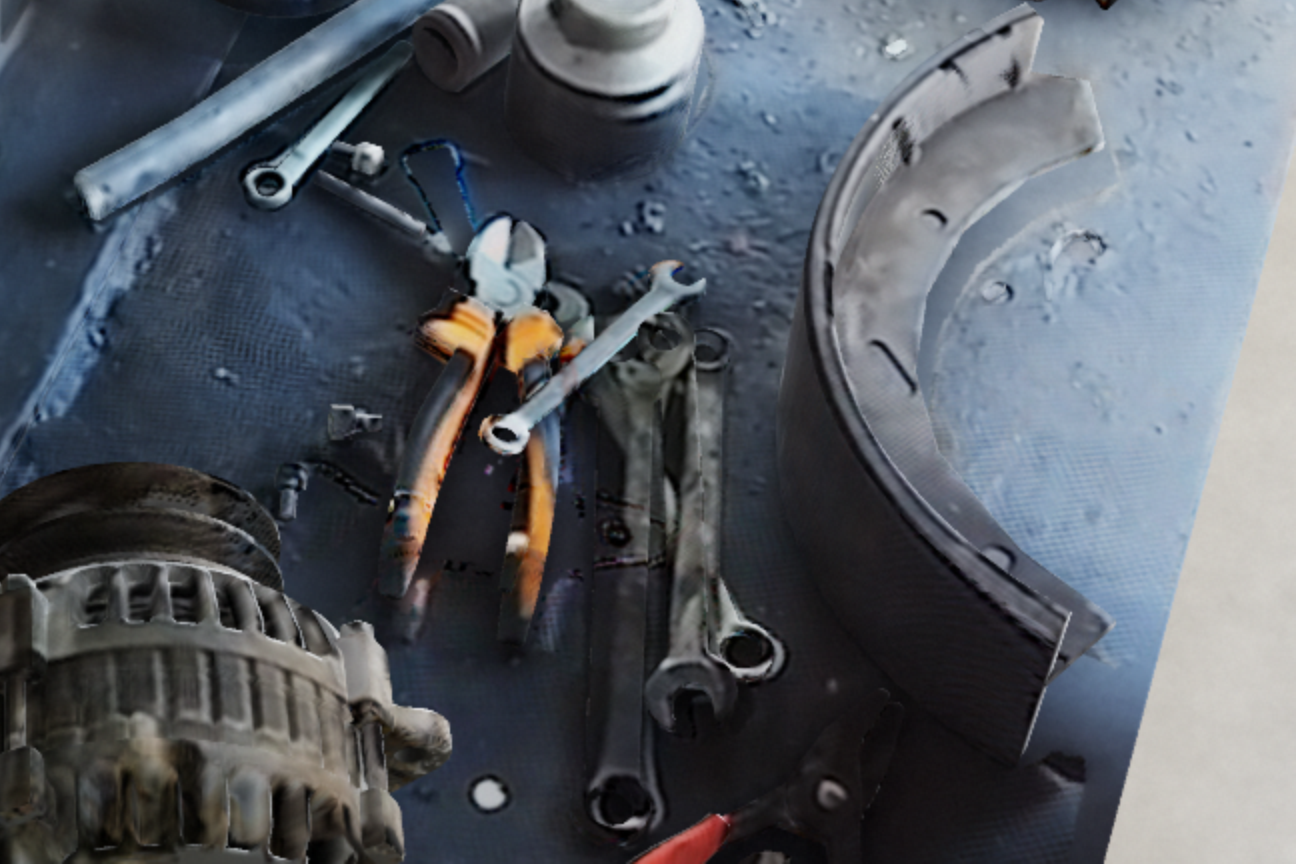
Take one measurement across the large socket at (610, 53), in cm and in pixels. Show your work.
Physical size ≈ 6.4 cm
Endpoints: (512, 39), (697, 66)
Apparent size = sqrt((697 - 512)^2 + (66 - 39)^2) = 187 px
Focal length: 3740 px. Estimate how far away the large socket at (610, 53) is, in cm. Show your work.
Depth = focal length * physical size / apparent size = 3740 * 6.4 / 187 = 128.0 cm
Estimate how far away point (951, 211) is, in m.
1.249
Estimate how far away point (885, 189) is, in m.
1.253
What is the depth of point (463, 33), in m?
1.295
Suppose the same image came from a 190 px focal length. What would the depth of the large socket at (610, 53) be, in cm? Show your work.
Depth = focal length * physical size / apparent size = 190 * 6.4 / 187 = 6.5 cm
